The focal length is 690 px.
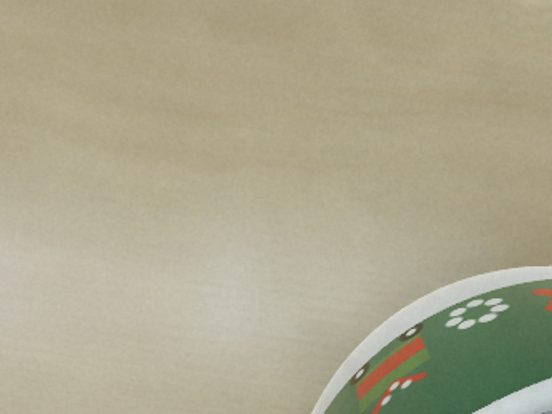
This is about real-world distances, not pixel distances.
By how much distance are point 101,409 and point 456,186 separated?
130 millimetres

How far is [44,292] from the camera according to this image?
215 millimetres

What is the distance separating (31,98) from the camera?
0.672ft

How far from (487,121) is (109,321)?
12.8 centimetres

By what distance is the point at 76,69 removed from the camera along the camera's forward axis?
202 millimetres

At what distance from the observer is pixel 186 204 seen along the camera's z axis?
20.7 cm

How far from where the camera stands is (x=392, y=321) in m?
0.15

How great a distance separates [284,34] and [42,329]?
0.12 meters

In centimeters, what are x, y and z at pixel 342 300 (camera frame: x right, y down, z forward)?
(2.0, 2.9, 20.9)

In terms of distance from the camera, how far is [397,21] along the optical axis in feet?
0.63

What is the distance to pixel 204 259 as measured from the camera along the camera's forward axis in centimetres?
21.0

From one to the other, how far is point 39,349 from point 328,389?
11.0cm

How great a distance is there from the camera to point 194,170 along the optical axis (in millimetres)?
205

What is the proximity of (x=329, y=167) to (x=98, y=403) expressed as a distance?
0.10 m

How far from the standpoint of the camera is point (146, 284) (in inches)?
8.37

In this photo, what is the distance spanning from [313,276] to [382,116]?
5.2 cm

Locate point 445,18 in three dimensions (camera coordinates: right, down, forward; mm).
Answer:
(47, -52, 192)

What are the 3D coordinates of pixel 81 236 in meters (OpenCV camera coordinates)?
(-0.058, 0.009, 0.211)
